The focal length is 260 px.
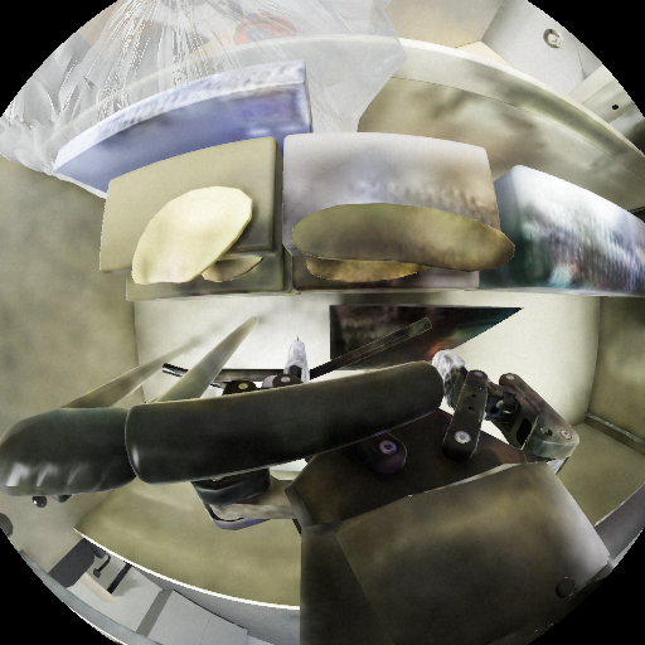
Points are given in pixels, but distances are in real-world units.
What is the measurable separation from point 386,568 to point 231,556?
0.650ft

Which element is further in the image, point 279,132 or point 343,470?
point 279,132

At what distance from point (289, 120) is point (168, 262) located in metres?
0.100

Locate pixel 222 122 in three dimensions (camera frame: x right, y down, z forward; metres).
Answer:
(-0.054, -0.108, 0.106)

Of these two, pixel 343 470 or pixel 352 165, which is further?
pixel 352 165

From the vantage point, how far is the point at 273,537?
165mm

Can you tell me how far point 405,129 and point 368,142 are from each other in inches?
2.46

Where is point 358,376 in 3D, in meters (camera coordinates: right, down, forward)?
(0.009, 0.013, 0.062)

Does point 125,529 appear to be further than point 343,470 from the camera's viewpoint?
Yes

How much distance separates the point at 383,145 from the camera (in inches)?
4.62

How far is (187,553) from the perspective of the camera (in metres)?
0.130

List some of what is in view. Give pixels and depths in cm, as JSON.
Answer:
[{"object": "black rod", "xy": [74, 440], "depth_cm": 3.0}]

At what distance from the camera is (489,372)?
0.819ft

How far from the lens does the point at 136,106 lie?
0.084m

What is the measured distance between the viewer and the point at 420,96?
109 millimetres

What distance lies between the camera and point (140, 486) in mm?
199

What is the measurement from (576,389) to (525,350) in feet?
0.470

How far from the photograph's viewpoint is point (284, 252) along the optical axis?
155 mm
